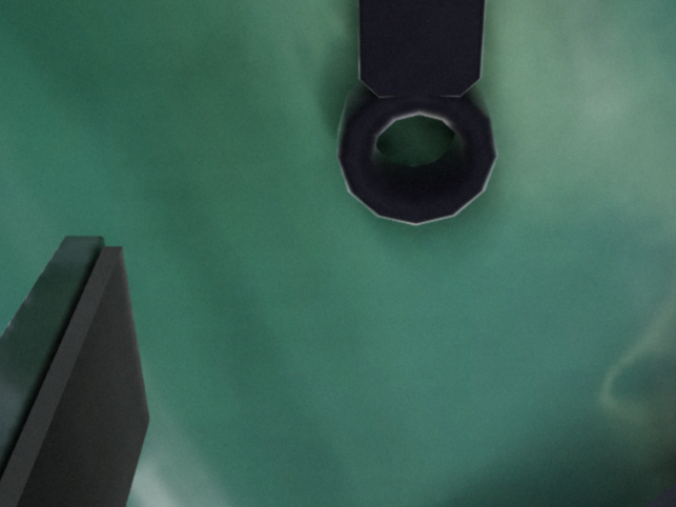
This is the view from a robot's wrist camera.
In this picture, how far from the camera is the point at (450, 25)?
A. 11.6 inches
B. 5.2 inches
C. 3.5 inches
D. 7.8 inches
B
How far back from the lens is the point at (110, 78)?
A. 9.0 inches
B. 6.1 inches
B
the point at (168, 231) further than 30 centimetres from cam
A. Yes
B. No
B
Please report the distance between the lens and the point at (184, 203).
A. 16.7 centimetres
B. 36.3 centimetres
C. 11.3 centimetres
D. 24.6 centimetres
A
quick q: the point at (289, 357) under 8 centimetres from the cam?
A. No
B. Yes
A
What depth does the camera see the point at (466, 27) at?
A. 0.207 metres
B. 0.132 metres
B
